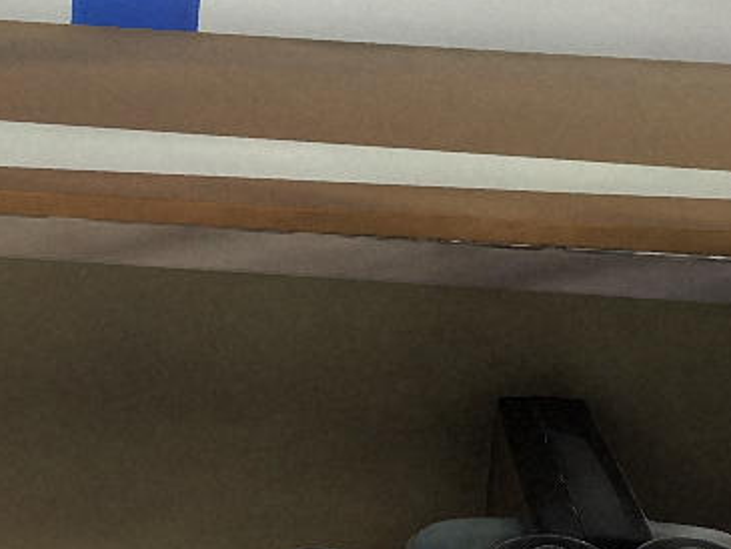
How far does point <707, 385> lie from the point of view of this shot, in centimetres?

16.8

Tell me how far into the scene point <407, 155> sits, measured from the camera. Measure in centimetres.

18.0

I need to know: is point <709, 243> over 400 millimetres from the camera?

No

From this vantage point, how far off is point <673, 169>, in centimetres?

18.4

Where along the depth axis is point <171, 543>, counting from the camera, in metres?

0.170

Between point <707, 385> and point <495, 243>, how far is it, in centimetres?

3.0

